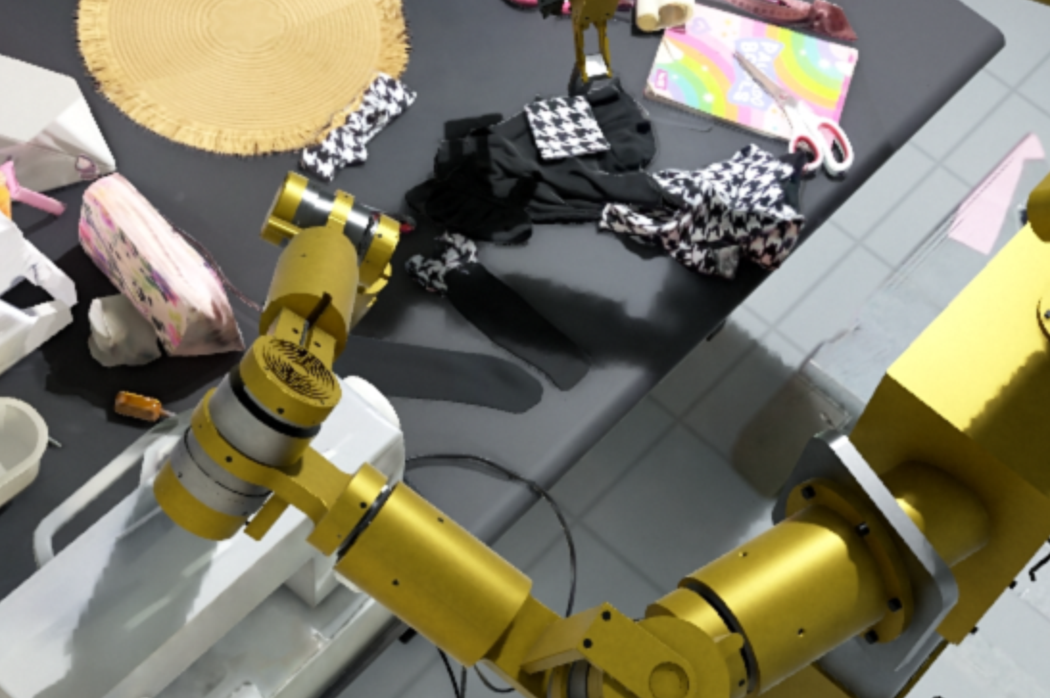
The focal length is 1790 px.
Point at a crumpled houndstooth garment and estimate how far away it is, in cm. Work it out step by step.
Position in the image: (730, 206)
Endpoints: (603, 211), (798, 211)
Apparent span = 798 - 603 = 195 px
Physical span ≈ 23.1 cm
Distance from the camera = focal length * physical span / apparent span = 1790 * 23.1 / 195 = 212.0 cm
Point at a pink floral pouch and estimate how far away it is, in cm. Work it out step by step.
Position in the image: (146, 282)
Endpoints: (88, 186), (223, 352)
Apparent span = sqrt((223 - 88)^2 + (352 - 186)^2) = 214 px
Physical span ≈ 21.4 cm
Distance from the camera = focal length * physical span / apparent span = 1790 * 21.4 / 214 = 179.0 cm
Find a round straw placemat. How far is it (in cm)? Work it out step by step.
Position in the image: (250, 60)
Endpoints: (71, 31), (406, 31)
Apparent span = 406 - 71 = 335 px
Physical span ≈ 39.0 cm
Distance from the camera = focal length * physical span / apparent span = 1790 * 39.0 / 335 = 208.4 cm
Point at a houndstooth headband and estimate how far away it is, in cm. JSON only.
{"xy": [392, 94], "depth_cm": 209.1}
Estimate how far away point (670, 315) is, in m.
2.005
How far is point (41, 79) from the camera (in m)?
1.970
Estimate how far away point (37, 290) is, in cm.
189.4
